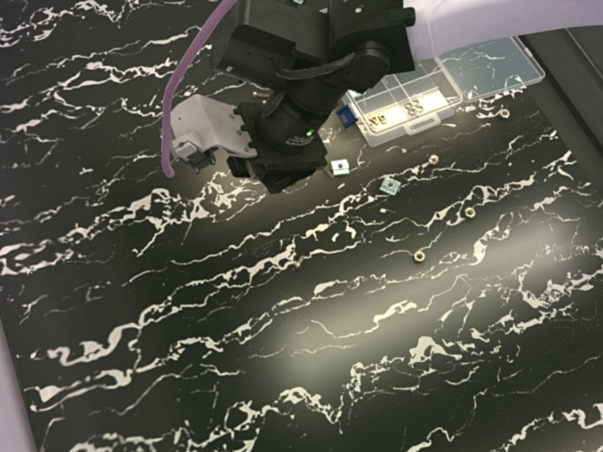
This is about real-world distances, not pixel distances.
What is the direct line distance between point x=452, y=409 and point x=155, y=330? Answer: about 13.1 inches
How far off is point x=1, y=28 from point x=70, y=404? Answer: about 20.9 inches
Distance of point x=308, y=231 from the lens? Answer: about 33.1 inches
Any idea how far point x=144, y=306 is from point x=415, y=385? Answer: about 12.3 inches
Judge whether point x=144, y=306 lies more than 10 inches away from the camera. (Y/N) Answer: Y
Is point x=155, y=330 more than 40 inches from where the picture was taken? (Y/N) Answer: N
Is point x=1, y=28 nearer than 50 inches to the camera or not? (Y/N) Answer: Y
